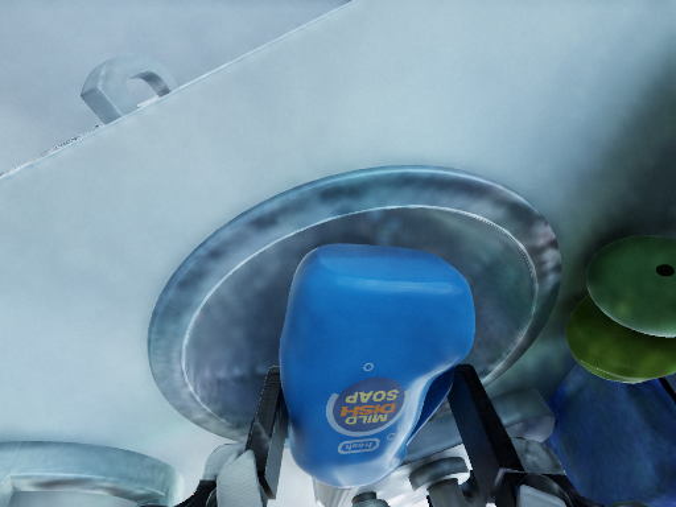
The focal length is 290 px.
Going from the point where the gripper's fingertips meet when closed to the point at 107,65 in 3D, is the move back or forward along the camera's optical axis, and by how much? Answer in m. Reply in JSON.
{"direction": "forward", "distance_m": 0.043}

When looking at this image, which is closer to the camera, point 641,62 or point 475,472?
point 641,62

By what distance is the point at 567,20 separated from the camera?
64 mm

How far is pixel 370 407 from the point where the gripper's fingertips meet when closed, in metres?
0.028

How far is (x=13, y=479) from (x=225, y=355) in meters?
0.081

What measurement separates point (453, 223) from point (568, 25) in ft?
0.257

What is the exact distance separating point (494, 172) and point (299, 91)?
0.190ft

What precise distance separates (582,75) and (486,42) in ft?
0.095

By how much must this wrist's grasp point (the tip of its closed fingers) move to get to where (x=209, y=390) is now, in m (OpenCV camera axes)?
(-0.069, 0.015, 0.004)

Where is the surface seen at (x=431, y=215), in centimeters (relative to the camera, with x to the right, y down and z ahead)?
(4.3, -1.8, 13.7)

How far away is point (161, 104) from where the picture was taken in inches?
2.35

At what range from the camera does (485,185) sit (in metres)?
0.083

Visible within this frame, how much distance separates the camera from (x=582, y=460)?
0.159 m

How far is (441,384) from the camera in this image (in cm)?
11.6

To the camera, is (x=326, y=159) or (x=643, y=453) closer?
(x=326, y=159)

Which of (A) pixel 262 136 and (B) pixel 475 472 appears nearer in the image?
(A) pixel 262 136

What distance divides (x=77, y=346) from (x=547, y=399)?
25.4 cm

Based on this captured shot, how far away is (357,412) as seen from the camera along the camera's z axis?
9.5cm

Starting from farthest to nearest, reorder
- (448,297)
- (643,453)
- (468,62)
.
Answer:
(643,453)
(448,297)
(468,62)

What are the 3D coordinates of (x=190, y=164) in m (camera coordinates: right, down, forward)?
(-0.034, -0.020, 0.067)

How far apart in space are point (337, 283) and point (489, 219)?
0.169 feet

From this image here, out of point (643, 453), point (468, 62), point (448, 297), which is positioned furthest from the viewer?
point (643, 453)

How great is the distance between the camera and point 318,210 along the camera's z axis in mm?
78

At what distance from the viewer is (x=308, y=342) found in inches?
3.39

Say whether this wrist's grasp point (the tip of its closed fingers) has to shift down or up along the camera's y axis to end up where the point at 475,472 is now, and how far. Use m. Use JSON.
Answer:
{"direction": "down", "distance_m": 0.028}

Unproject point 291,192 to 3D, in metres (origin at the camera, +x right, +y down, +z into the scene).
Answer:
(-0.012, -0.016, 0.075)

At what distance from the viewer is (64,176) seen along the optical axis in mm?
64
